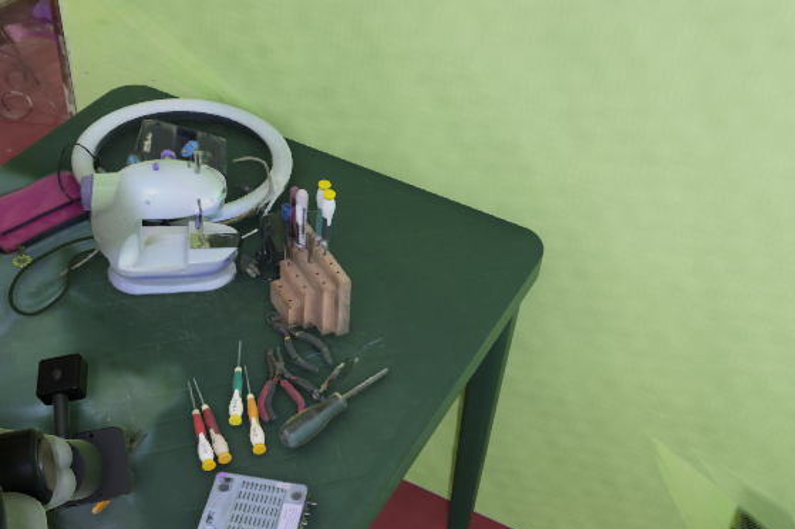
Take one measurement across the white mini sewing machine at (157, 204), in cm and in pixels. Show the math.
Actual size ≈ 17.8 cm
Opposite edges: (142, 153), (183, 292)
Size in the image = sqrt((183 - 142)^2 + (292 - 153)^2) = 145 px
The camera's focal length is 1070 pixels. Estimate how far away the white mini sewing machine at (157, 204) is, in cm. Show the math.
Distance from the camera = focal length * actual size / size in the image = 1070 * 17.8 / 145 = 131.4 cm
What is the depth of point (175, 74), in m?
1.63
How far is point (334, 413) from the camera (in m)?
1.21
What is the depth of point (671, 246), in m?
1.42
